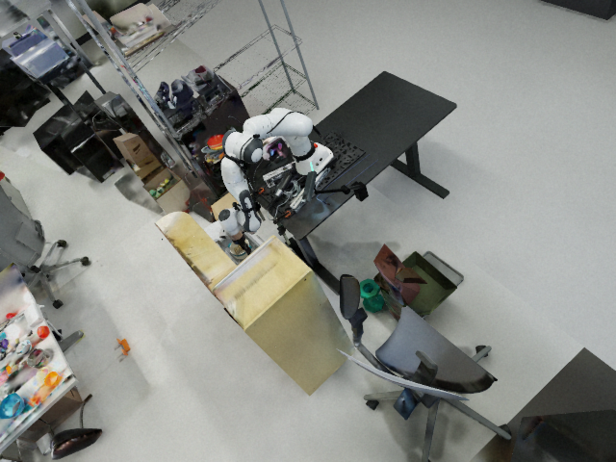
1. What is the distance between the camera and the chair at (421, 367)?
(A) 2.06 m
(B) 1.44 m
(A)
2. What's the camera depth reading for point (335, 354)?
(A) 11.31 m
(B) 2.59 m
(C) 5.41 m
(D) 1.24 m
(B)
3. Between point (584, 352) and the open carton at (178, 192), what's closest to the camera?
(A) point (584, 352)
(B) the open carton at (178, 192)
(A)
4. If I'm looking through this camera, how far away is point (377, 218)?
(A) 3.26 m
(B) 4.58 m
(A)
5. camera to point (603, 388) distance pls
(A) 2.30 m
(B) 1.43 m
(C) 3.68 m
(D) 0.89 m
(A)
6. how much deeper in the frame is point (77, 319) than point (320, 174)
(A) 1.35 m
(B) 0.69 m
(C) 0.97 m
(C)
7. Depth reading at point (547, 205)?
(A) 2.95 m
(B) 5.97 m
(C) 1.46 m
(A)
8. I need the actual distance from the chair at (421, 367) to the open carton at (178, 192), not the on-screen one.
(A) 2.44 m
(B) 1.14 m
(A)
